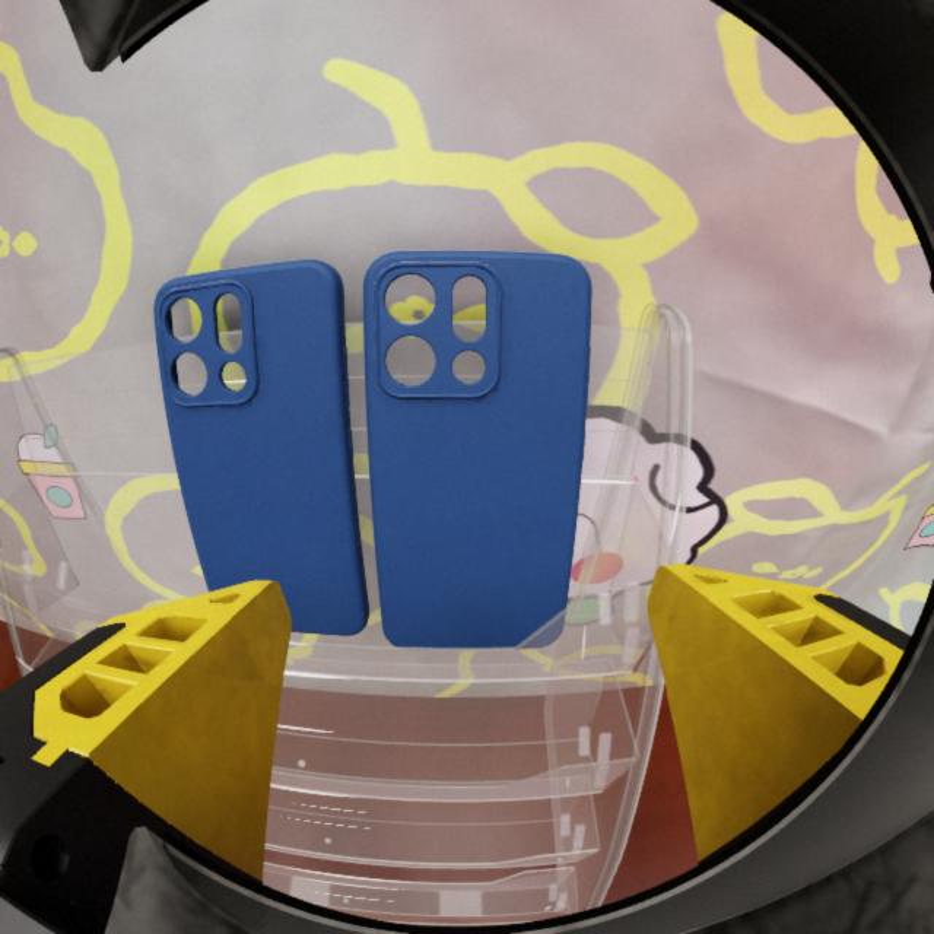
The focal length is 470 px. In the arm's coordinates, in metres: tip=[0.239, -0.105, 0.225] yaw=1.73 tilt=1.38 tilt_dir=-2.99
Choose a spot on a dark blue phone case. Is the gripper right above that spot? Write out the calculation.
Dark blue phone case: pixel (463, 463)
Going straight down, the gripper lands at: (464, 767)
Error right in the picture: about 0.001 m
Error up in the picture: about 0.064 m
Picture right, in the arm's axes = (cos(yaw), sin(yaw)) = (cos(1.73), sin(1.73)) = (-0.159, 0.987)
Picture up, in the arm's axes = (-sin(yaw), cos(yaw)) = (-0.987, -0.159)
Move = error right * picture right + error up * picture up = 0.001 * (-0.159, 0.987) + 0.064 * (-0.987, -0.159) = (-0.063, -0.009) m
Target = tip + move = (0.239, -0.105) + (-0.063, -0.009) = (0.176, -0.114) m
Distance to move = sqrt((-0.063)^2 + (-0.009)^2) = 0.064 m
Lined up (within 0.02 m)? 0.064 >= 0.02, so no
